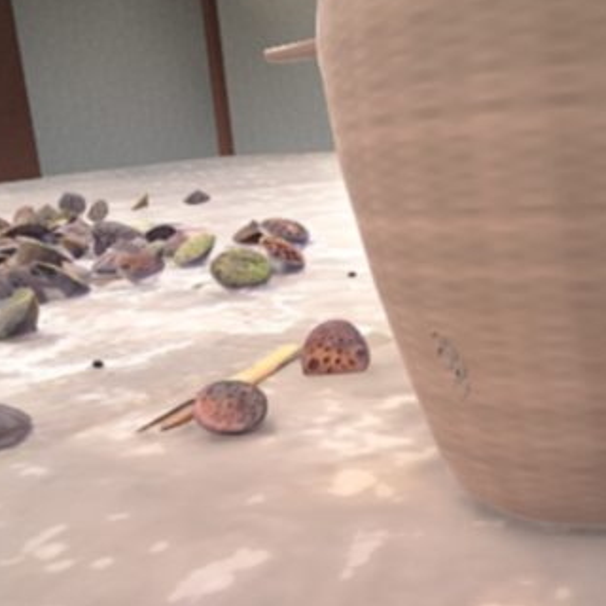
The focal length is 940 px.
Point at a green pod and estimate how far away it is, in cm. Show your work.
Position in the image: (230, 273)
Endpoints: (210, 270), (272, 270)
Apparent size = 272 - 210 = 62 px
True size ≈ 11.2 cm
Distance = focal length × true size / apparent size = 940 × 11.2 / 62 = 169.8 cm
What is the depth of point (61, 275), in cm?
171.8
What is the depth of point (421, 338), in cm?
66.1
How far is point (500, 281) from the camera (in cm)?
59.2
